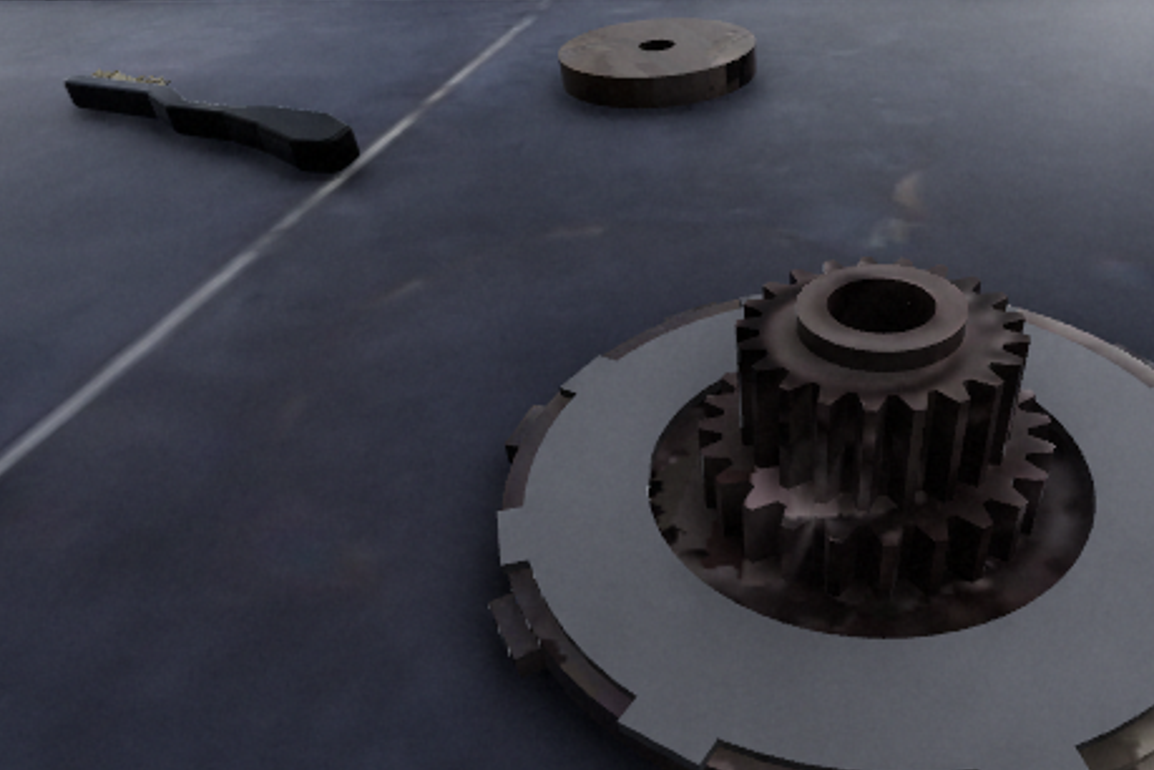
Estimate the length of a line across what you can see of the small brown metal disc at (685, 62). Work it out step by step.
Actual span ≈ 6.1 cm
Edges: (560, 62), (756, 62)
Span in the image = 756 - 560 = 196 px
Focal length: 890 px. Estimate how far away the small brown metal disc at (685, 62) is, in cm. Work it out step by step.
Distance = focal length * actual span / span in the image = 890 * 6.1 / 196 = 27.7 cm
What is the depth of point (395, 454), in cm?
15.2
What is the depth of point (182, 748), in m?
0.111
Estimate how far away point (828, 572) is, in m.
0.115
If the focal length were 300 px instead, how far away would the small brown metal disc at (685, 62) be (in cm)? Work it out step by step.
Distance = focal length * actual span / span in the image = 300 * 6.1 / 196 = 9.3 cm
